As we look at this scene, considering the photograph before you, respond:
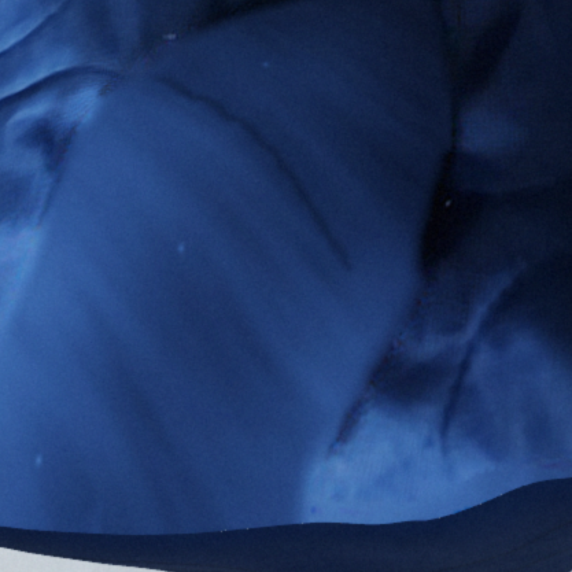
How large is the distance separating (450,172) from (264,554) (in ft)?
0.42

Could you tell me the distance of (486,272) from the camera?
250mm

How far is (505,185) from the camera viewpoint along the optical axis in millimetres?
252

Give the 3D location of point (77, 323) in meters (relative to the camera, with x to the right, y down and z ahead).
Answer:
(-0.060, 0.011, 0.269)

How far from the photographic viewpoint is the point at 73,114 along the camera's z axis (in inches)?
10.91

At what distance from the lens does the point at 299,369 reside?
0.849 feet

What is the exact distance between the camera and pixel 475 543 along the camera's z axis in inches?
11.10

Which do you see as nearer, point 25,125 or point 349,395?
point 349,395

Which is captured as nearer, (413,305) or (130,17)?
(413,305)

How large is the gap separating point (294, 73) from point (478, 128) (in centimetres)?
5.5

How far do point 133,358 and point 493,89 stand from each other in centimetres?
12.7

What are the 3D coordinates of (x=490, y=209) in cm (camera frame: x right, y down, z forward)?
(5.5, -2.1, 25.2)

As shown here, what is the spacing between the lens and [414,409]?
0.25 m

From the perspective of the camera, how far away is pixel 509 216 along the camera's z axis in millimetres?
250

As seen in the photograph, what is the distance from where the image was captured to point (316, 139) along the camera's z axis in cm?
26.4

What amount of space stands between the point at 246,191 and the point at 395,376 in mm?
66

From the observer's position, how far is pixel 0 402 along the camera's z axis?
0.892ft

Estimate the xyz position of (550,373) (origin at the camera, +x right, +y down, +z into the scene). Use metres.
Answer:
(0.069, 0.023, 0.242)

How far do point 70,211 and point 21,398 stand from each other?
0.06 m

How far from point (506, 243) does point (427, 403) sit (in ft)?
0.16

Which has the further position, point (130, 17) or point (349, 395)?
point (130, 17)
